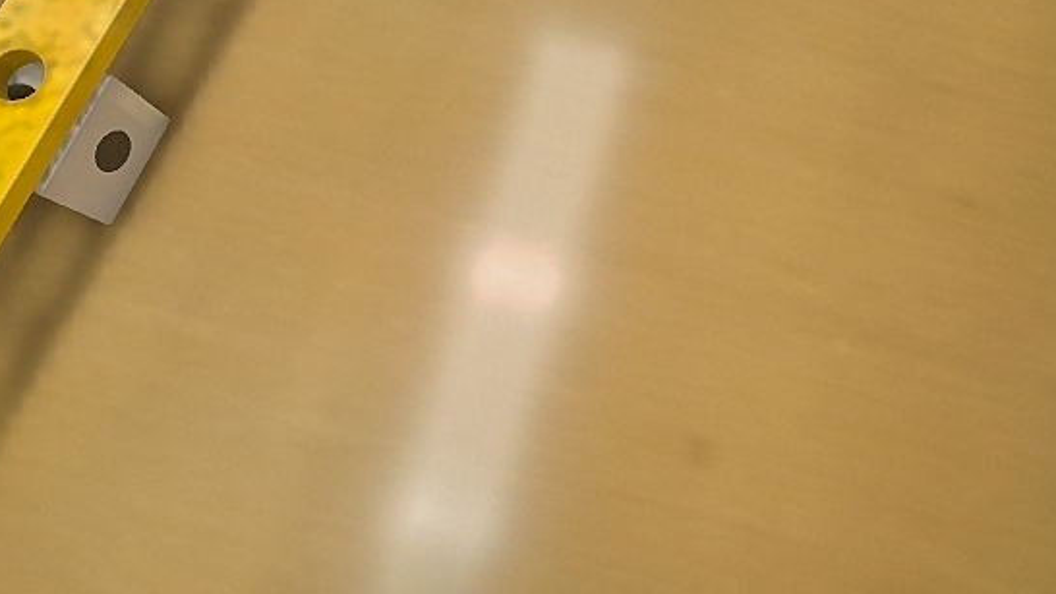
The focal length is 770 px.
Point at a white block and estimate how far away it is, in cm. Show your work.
Position in the image: (80, 169)
Edge pixels: (71, 208), (139, 95)
Span in the image = √((139 - 71)² + (208 - 95)²) = 132 px
True span ≈ 3.0 cm
Distance = focal length · true span / span in the image = 770 · 3.0 / 132 = 17.5 cm
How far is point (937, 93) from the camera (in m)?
0.198
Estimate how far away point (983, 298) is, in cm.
18.7
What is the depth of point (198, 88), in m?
0.195
